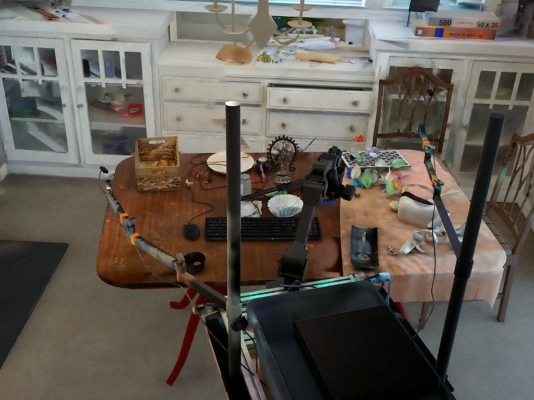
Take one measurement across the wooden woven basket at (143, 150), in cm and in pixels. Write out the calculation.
Real size ≈ 18.8 cm
Opposite edges: (135, 165), (179, 163)
Size in the image = √((179 − 135)² + (165 − 163)²) = 44 px
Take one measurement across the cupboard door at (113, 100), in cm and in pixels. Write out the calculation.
Real size ≈ 49.7 cm
Opposite edges: (78, 103), (153, 98)
Size in the image = √((153 − 78)² + (103 − 98)²) = 75 px
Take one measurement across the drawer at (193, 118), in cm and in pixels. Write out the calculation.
Real size ≈ 19.2 cm
Opposite edges: (193, 131), (195, 103)
Size in the image = √((195 − 193)² + (131 − 103)²) = 28 px
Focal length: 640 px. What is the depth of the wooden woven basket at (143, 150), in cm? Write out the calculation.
Distance from the camera = focal length × real size / size in the image = 640 × 18.8 / 44 = 273.5 cm
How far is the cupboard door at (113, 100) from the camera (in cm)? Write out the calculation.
Distance from the camera = focal length × real size / size in the image = 640 × 49.7 / 75 = 424.1 cm
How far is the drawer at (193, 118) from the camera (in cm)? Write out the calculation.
Distance from the camera = focal length × real size / size in the image = 640 × 19.2 / 28 = 438.9 cm
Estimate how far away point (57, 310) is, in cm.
324.9
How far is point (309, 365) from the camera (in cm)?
161.9
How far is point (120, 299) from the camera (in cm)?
333.8
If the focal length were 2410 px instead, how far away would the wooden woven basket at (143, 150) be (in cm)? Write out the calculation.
Distance from the camera = focal length × real size / size in the image = 2410 × 18.8 / 44 = 1029.7 cm
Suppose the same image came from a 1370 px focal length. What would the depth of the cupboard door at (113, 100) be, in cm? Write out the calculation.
Distance from the camera = focal length × real size / size in the image = 1370 × 49.7 / 75 = 907.9 cm
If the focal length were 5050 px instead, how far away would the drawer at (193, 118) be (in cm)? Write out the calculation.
Distance from the camera = focal length × real size / size in the image = 5050 × 19.2 / 28 = 3462.9 cm
